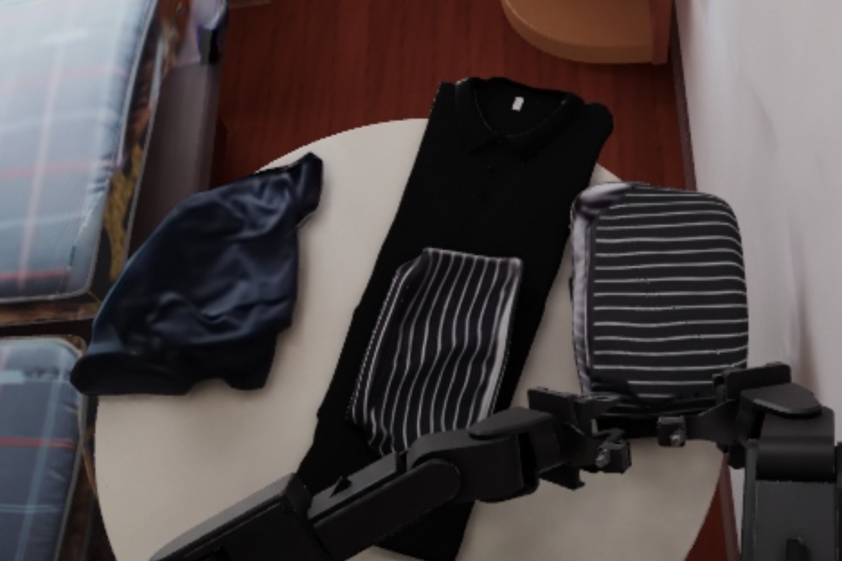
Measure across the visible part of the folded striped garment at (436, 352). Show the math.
Real span ≈ 17.5 cm
Endpoints: (372, 333), (503, 373)
Apparent span = √((503 - 372)² + (373 - 333)²) = 137 px
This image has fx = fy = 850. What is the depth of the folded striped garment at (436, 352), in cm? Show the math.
Depth = focal length × real span / apparent span = 850 × 17.5 / 137 = 108.6 cm
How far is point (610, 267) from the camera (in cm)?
101.0
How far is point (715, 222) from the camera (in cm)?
101.4
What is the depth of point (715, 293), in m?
0.974
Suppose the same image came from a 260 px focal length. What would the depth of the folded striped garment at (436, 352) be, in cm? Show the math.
Depth = focal length × real span / apparent span = 260 × 17.5 / 137 = 33.2 cm
